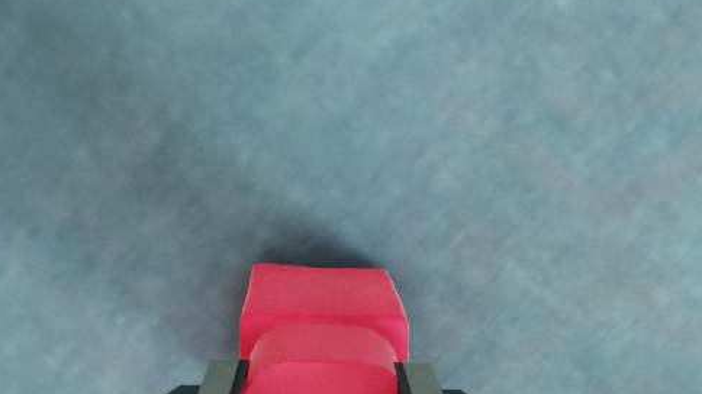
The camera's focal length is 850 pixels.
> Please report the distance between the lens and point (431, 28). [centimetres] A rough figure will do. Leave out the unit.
19
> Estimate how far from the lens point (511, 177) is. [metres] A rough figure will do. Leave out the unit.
0.20
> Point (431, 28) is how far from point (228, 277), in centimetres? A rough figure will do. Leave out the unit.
7
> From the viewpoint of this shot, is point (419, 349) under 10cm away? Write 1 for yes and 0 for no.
0
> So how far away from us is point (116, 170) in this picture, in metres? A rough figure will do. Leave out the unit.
0.19
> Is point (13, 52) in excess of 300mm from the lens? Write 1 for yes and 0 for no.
0
